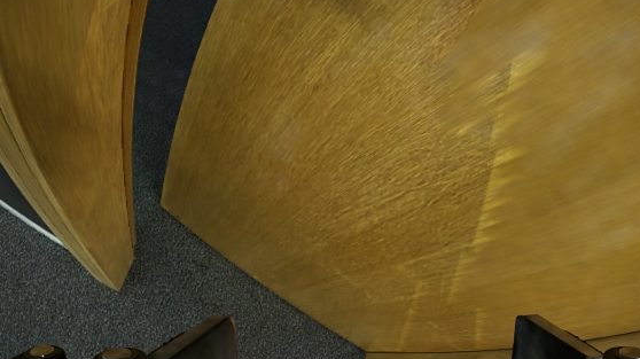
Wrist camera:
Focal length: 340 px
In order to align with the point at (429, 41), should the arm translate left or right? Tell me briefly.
Right for the point at (429, 41).
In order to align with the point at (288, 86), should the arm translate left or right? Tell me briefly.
Left for the point at (288, 86).
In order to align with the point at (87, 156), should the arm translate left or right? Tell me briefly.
Left for the point at (87, 156).
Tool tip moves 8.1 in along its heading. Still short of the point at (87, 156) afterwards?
No.
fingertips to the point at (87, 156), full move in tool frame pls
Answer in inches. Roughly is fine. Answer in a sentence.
Go 10 in left, 4 in up and 5 in forward.
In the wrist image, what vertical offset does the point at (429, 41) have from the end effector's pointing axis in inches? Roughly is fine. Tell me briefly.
9 in up in the tool frame.
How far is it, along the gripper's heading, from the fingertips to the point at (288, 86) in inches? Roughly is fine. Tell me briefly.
About 12 in along the axis.
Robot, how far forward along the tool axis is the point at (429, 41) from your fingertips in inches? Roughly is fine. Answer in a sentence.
The point at (429, 41) is 8 in ahead.
